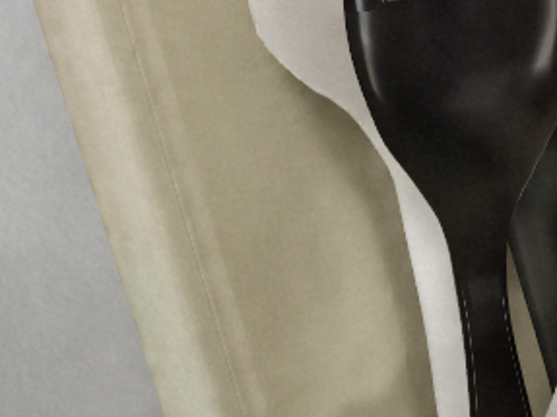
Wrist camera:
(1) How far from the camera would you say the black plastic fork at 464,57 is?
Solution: 15.7cm
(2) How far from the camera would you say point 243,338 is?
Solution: 15.3cm
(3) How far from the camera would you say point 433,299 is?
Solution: 18.2cm
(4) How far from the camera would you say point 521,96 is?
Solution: 16.0cm
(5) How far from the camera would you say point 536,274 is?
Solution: 18.1cm
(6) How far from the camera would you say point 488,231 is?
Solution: 17.4cm
